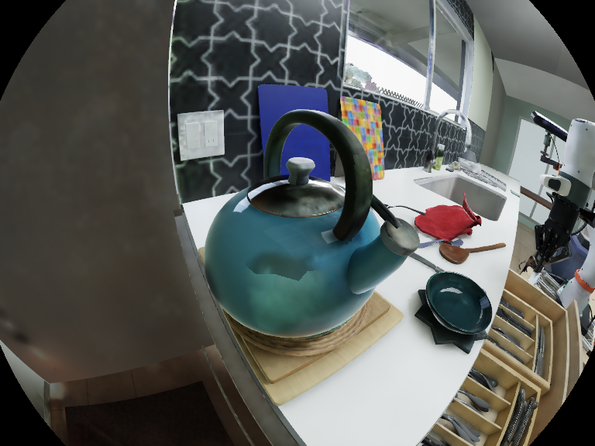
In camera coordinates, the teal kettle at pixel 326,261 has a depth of 6.6 in.
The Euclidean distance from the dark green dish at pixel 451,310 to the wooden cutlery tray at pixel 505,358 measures 12.6 in.
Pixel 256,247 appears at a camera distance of 6.7 in.
